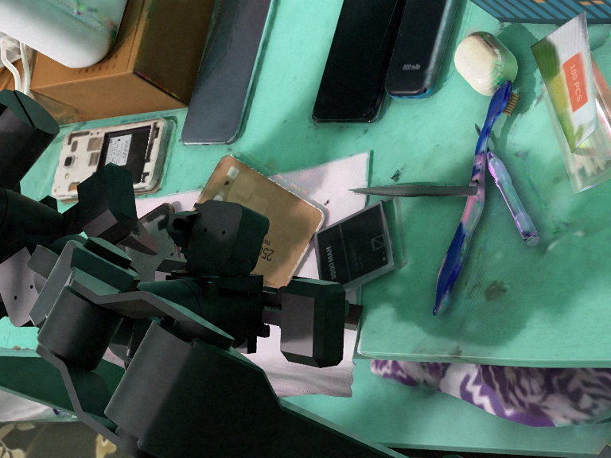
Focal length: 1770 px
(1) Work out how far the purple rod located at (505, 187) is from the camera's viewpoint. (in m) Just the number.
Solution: 1.36
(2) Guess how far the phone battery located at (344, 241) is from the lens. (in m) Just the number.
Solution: 1.46
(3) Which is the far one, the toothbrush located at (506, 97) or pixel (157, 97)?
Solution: pixel (157, 97)
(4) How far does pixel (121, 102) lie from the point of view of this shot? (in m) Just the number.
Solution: 1.69
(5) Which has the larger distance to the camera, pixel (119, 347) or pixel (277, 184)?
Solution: pixel (277, 184)
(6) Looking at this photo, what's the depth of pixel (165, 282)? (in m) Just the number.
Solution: 1.29
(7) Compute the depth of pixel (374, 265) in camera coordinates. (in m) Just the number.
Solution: 1.43
